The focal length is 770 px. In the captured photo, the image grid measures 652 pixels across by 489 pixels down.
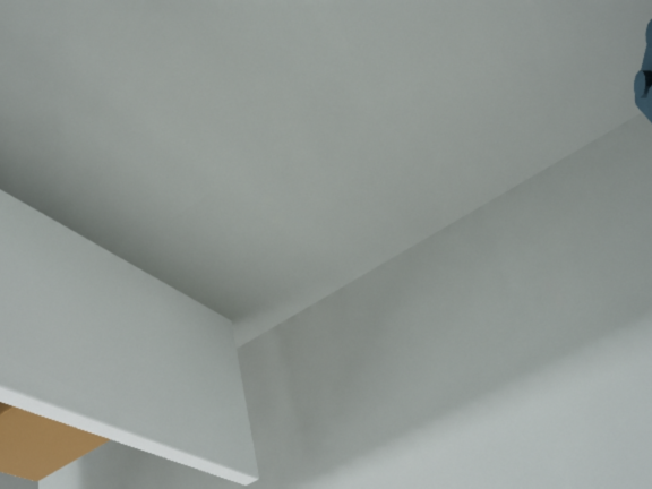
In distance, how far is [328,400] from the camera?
2.659ft

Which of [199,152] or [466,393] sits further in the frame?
[466,393]

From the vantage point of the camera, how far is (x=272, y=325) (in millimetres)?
895

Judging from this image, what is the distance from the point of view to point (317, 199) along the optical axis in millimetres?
746

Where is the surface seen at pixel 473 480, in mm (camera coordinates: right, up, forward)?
(130, -208, 688)

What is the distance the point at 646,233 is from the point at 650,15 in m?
0.19

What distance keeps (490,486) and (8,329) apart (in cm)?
42.1

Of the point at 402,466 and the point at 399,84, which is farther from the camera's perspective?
the point at 402,466

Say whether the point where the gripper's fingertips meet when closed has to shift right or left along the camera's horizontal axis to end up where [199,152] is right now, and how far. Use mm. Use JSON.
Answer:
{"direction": "left", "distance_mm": 107}

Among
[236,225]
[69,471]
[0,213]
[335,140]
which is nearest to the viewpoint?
[0,213]

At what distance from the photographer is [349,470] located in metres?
0.76

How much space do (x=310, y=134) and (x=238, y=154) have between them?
0.07 m

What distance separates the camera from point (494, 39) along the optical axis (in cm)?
64.4

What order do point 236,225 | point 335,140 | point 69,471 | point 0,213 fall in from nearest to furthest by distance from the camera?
1. point 0,213
2. point 335,140
3. point 236,225
4. point 69,471

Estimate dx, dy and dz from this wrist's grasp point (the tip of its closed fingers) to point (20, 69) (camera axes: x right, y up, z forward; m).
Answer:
(-0.223, 0.098, 0.463)

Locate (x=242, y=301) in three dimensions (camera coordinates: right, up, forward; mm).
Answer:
(-92, -63, 847)

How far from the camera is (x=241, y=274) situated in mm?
809

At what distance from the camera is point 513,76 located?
2.235 ft

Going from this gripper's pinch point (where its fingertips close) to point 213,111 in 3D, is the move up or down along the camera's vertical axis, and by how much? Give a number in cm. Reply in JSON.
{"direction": "up", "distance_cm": 7.8}

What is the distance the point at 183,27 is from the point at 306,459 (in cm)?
45.1

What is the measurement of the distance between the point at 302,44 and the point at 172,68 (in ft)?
0.34

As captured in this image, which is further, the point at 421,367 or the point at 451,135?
the point at 421,367

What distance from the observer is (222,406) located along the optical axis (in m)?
0.76

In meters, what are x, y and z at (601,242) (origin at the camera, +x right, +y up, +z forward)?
(0.252, 0.002, 0.720)

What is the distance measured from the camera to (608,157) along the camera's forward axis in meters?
0.75

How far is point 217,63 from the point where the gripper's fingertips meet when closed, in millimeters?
518

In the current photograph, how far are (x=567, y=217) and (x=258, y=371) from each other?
37.6 cm
